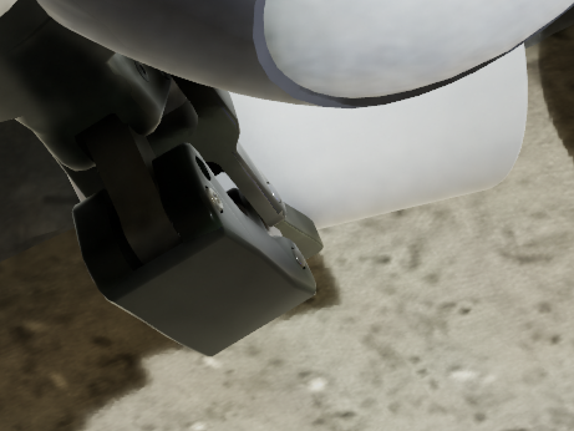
What depth does the camera see the spot at pixel (x=296, y=290) at? Use inches.
The spot at pixel (x=296, y=290) has a depth from the camera of 24.6 in.
quick q: the spot at pixel (x=183, y=176) under 10 in from the cam? (yes/no)
no
How far does the spot at pixel (x=296, y=290) sit from the spot at pixel (x=204, y=401)? Use inches.
The straight-line distance between the spot at pixel (x=204, y=401) and the spot at pixel (x=296, y=290) is 6.5 in.
which one closer to camera, the spot at pixel (x=62, y=275) or the spot at pixel (x=333, y=46)?
Checking the spot at pixel (x=62, y=275) against the spot at pixel (x=333, y=46), the one with less depth is the spot at pixel (x=333, y=46).
Of the two, the spot at pixel (x=150, y=76) and the spot at pixel (x=534, y=201), which one is farther back?
Comparing the spot at pixel (x=150, y=76) with the spot at pixel (x=534, y=201), the object at greater depth is the spot at pixel (x=534, y=201).
Give me the range from the camera to the spot at pixel (x=204, y=401). Use inches.
Along the camera's viewing axis, the spot at pixel (x=204, y=401) is 30.9 in out.
How far does the spot at pixel (x=183, y=176) sit from the spot at pixel (x=333, y=46)? Use inches.
Between the spot at pixel (x=333, y=46) and the spot at pixel (x=183, y=176), the distance is 7.8 in.
